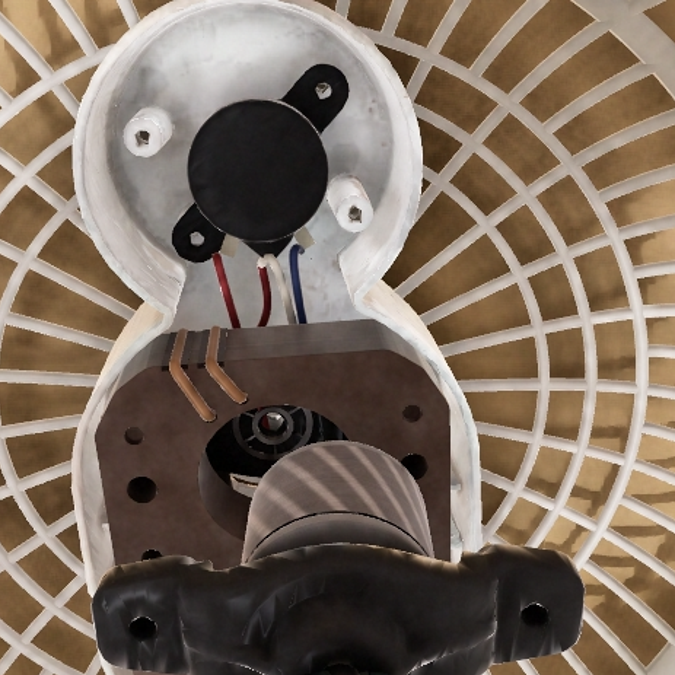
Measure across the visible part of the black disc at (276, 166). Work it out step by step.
Actual size ≈ 2.3 cm
Edge pixels: (189, 147), (327, 178)
Apparent size = √((327 − 189)² + (178 − 147)²) = 141 px
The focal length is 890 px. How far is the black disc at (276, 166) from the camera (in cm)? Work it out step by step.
Distance = focal length × actual size / apparent size = 890 × 2.3 / 141 = 14.5 cm
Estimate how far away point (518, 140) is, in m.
0.169
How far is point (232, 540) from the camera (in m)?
0.153
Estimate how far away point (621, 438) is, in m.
0.190
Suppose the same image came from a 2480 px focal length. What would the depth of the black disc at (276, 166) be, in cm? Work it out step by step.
Distance = focal length × actual size / apparent size = 2480 × 2.3 / 141 = 40.5 cm
